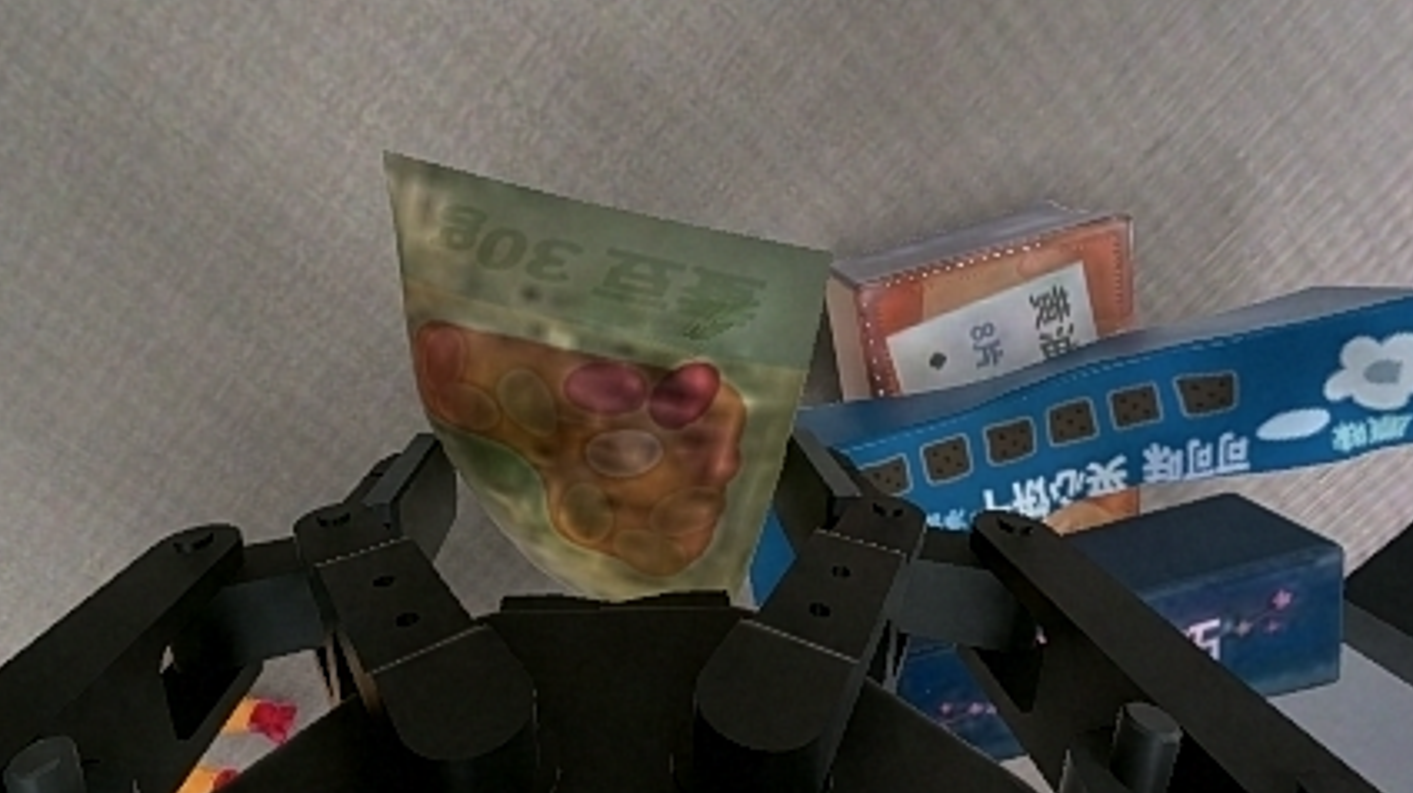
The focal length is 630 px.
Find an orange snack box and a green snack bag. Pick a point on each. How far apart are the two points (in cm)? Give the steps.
Orange snack box: pixel (888, 324), depth ≈ 21.3 cm
Green snack bag: pixel (651, 361), depth ≈ 12.5 cm
Difference in the image plane ≈ 8.2 cm
Depth difference = 21.3 − 12.5 = 8.8 cm
Straight-line distance = √(difference in the image plane² + depth difference²) = √(8.2² + 8.8²) = 12.0 cm
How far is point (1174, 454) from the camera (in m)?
0.191
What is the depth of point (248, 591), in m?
0.095
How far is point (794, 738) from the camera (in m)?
0.053
